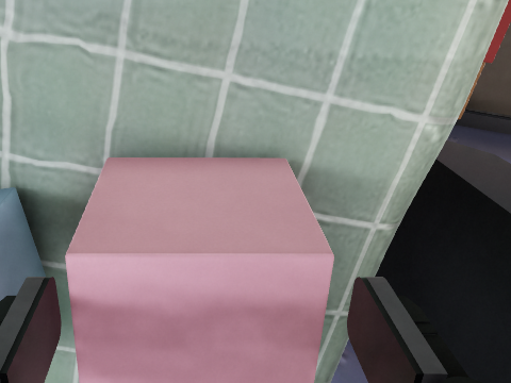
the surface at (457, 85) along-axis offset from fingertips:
5.6 cm
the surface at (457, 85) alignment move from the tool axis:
right by 9.4 cm, then up by 4.9 cm
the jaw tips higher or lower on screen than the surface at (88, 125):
lower
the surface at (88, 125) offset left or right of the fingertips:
left by 4.2 cm
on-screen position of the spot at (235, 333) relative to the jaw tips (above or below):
below
